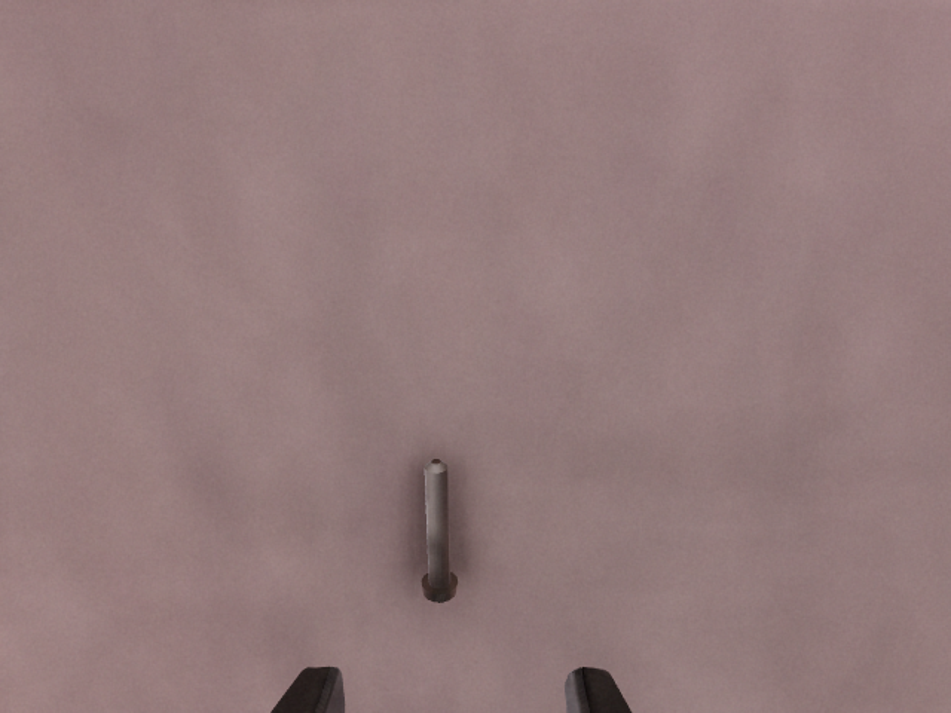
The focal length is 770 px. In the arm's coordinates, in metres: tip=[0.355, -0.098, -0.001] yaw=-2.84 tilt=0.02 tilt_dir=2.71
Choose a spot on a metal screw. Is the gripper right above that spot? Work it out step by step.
Metal screw: pixel (440, 581)
Where the gripper would land: (459, 523)
Error right in the image: about -0.003 m
Error up in the image: about -0.009 m
Image right, in the arm's axes = (cos(yaw), sin(yaw)) = (cos(-2.84), sin(-2.84)) = (-0.955, -0.297)
Image up, in the arm's axes = (-sin(yaw), cos(yaw)) = (0.297, -0.955)
Move = error right * image right + error up * image up = -0.003 * (-0.955, -0.297) + (-0.009) * (0.297, -0.955) = (0.000, 0.009) m
Target = tip + move = (0.355, -0.098) + (0.000, 0.009) = (0.355, -0.089) m
Distance to move = sqrt(0.000^2 + 0.009^2) = 0.009 m
Lined up (within 0.02 m)? 0.009 < 0.02, so yes
